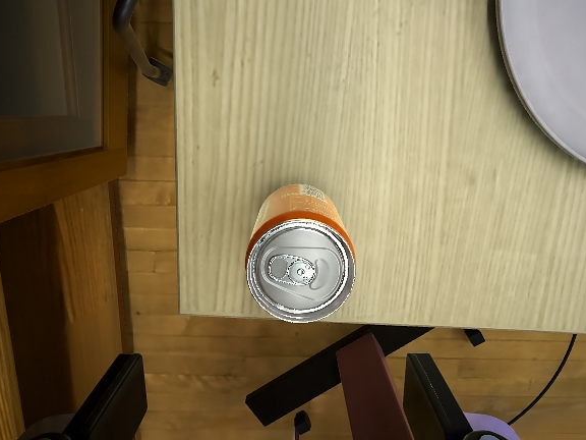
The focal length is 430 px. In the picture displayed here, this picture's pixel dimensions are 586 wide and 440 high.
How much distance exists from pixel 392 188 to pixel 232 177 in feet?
0.376

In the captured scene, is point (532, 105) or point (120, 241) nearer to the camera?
point (532, 105)

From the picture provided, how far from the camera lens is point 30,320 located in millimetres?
953

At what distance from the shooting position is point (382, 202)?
30.8 cm

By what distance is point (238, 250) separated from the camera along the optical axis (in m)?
0.316

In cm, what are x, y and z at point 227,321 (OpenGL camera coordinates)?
(-17.0, -26.2, -110.6)

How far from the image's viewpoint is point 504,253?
1.043 feet

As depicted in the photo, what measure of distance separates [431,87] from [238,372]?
1018 millimetres

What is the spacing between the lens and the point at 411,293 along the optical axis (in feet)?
1.068

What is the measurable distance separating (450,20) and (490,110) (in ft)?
0.216

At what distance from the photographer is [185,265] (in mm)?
319

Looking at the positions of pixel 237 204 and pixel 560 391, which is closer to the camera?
pixel 237 204

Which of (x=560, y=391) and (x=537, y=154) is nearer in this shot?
(x=537, y=154)

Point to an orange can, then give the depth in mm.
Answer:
(302, 288), 214 mm

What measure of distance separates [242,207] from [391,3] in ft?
0.551

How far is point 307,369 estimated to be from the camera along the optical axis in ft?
3.392

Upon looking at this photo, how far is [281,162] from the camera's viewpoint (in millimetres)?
301

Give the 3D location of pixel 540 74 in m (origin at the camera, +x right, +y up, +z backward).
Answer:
(0.165, 0.096, -0.283)
